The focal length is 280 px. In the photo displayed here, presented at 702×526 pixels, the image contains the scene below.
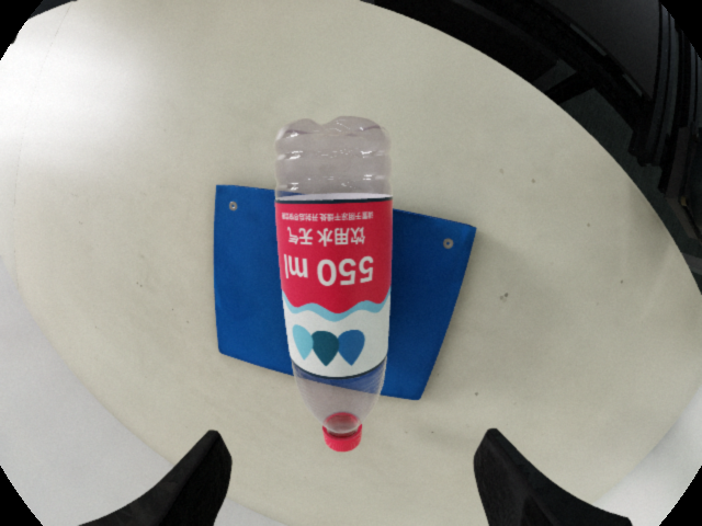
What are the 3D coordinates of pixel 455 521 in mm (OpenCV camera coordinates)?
(168, 414, 288)

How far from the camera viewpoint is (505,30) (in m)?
0.314

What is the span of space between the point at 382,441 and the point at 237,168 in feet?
0.966

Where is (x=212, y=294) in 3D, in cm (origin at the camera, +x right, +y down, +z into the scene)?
(-12.7, 2.9, 23.3)

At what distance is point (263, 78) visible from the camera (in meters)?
0.182

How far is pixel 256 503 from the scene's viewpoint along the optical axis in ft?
1.085

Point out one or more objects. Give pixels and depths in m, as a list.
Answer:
- water bottle [352, 317]: 0.134 m

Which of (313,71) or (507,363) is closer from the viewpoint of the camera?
(313,71)

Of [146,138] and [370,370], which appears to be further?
[146,138]

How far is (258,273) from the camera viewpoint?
0.201 meters

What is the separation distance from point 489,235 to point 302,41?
0.212 metres

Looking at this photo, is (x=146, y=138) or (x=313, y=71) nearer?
(x=313, y=71)

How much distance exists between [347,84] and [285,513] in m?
0.583

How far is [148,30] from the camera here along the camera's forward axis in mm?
175

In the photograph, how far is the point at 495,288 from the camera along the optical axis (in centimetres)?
19.9

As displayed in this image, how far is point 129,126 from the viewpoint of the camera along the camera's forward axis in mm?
205

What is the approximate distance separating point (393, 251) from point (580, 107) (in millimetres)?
1197

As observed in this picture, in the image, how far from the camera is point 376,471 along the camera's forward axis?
266 millimetres
